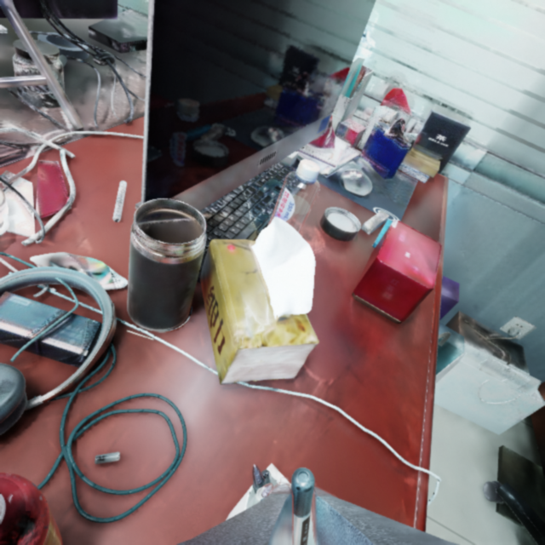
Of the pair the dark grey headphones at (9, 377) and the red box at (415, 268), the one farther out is the red box.
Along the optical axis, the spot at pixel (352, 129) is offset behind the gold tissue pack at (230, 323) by 62.1 centimeters.
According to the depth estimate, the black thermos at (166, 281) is 39.5 centimeters from the camera.
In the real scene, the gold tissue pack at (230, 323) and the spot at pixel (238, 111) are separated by 28.5 centimeters, point to point.
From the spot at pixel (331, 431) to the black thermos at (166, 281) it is 26.4 centimeters.
